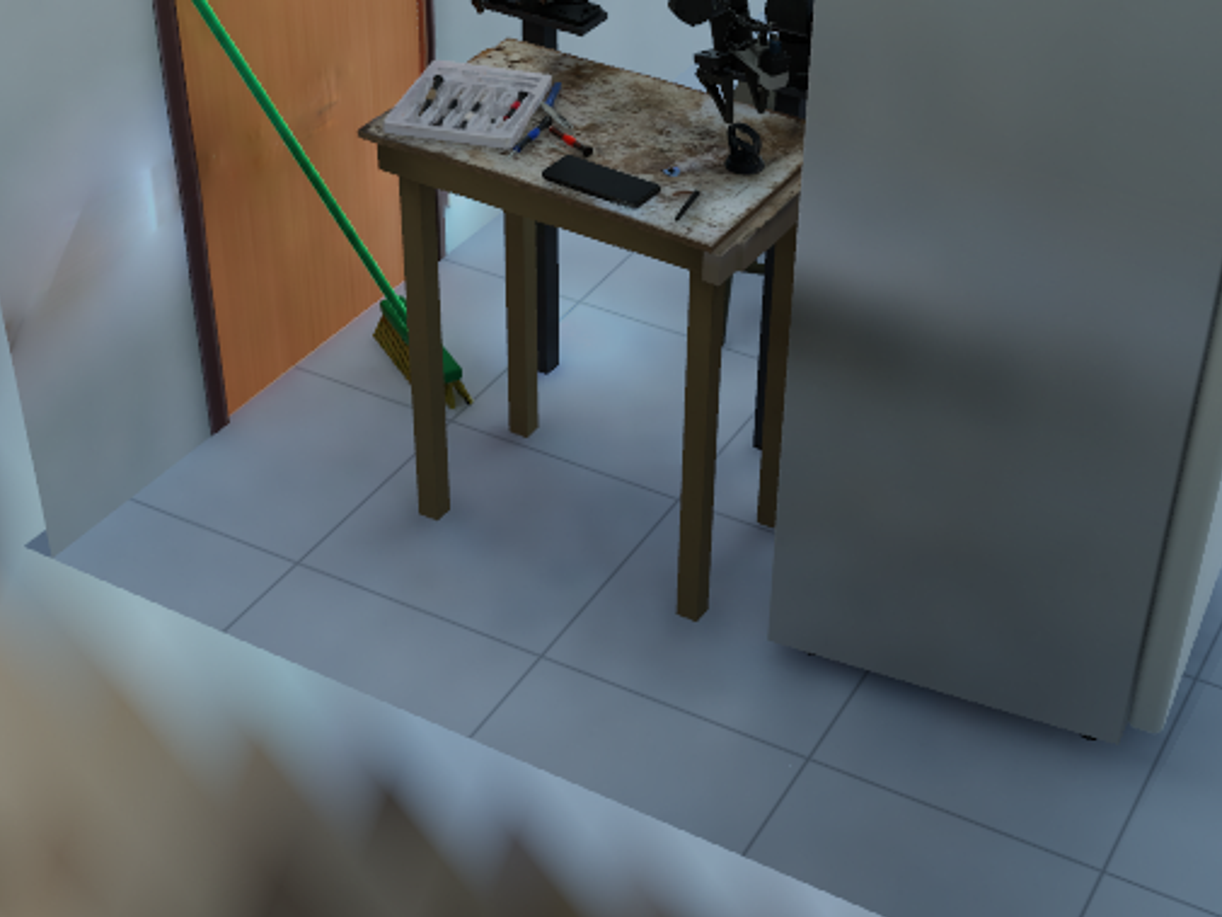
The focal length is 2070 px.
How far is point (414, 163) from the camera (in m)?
2.963
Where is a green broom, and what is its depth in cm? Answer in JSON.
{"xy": [390, 323], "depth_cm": 374.4}
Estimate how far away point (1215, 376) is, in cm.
261.2
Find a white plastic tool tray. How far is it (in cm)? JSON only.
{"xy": [516, 81], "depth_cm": 308.0}
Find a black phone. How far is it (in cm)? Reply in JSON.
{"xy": [584, 172], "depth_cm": 288.0}
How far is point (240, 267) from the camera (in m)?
3.485
